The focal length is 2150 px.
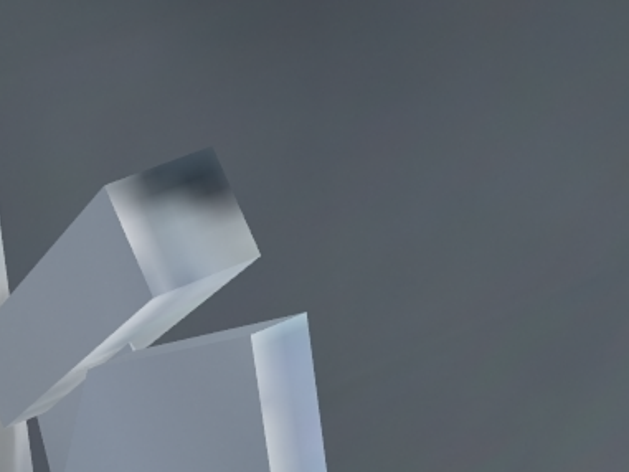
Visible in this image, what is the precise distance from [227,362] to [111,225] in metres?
0.048

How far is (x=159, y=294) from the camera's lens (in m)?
0.312

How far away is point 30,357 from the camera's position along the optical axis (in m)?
0.382

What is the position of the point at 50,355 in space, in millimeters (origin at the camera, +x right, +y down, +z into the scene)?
(-46, 21, 371)

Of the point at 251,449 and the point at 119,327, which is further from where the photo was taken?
the point at 119,327

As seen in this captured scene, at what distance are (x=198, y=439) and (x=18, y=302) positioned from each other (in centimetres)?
8.9

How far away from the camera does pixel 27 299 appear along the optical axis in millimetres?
371

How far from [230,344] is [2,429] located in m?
0.170

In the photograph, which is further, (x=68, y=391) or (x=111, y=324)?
(x=68, y=391)

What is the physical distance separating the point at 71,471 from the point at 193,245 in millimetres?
64

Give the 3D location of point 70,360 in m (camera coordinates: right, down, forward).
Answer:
(-0.041, 0.021, 0.361)

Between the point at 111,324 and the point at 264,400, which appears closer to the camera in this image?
the point at 264,400

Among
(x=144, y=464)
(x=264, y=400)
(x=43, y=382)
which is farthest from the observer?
(x=43, y=382)

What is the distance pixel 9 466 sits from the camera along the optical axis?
1.441 feet

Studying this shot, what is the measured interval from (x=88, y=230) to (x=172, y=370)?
0.040 meters

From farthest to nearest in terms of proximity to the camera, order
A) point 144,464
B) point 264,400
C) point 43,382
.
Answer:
point 43,382, point 144,464, point 264,400

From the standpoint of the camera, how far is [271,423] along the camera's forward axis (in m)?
0.273

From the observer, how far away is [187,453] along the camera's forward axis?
0.996 feet

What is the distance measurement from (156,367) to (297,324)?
1.58 inches

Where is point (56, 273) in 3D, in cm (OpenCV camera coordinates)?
(-4.2, 0.6, 35.0)

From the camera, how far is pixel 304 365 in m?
0.272

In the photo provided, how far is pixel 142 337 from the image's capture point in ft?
1.186

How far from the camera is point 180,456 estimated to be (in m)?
0.307
